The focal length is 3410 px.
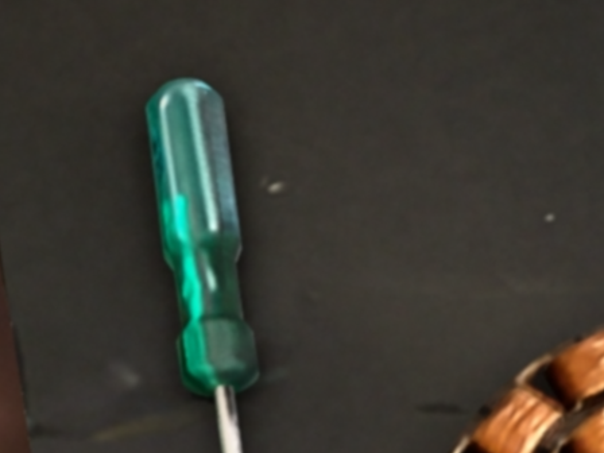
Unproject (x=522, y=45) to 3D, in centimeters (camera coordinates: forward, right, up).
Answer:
(85.4, 5.5, 4.5)

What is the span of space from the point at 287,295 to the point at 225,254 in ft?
0.070

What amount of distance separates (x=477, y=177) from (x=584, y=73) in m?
0.041

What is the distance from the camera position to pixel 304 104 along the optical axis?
0.845 metres

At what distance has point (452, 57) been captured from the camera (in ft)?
2.795

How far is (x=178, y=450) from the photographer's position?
0.797 metres

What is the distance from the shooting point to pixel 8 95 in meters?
0.846

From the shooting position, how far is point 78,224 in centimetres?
82.8

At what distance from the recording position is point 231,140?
2.755 feet

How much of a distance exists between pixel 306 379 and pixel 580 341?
0.258 ft

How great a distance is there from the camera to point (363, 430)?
800mm

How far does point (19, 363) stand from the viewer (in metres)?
0.809

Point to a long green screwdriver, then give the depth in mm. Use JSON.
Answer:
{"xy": [206, 184], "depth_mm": 812}

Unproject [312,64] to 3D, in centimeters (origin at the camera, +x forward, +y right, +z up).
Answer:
(85.1, 0.3, 4.0)

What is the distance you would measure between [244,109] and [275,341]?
0.214ft
